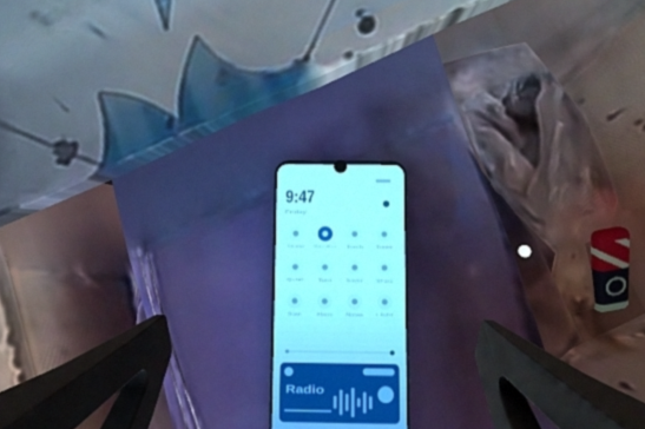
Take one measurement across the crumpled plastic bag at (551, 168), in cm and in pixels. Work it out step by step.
Real size ≈ 6.6 cm
Endpoints: (500, 194), (597, 146)
Apparent size = √((597 - 500)² + (194 - 146)²) = 108 px
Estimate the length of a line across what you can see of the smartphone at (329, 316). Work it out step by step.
Real size ≈ 7.1 cm
Endpoints: (271, 316), (407, 316)
Apparent size = 407 - 271 = 136 px
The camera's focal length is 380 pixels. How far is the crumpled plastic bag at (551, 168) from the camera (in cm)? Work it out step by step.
Distance = focal length × real size / apparent size = 380 × 6.6 / 108 = 23.2 cm
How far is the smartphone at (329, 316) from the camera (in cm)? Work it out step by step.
Distance = focal length × real size / apparent size = 380 × 7.1 / 136 = 19.8 cm
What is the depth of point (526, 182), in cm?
24.4
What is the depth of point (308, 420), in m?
0.193
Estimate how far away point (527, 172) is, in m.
0.242
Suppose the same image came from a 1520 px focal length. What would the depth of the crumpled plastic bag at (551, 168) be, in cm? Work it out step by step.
Distance = focal length × real size / apparent size = 1520 × 6.6 / 108 = 92.9 cm
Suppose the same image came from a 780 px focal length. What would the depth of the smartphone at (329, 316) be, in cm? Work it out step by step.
Distance = focal length × real size / apparent size = 780 × 7.1 / 136 = 40.7 cm
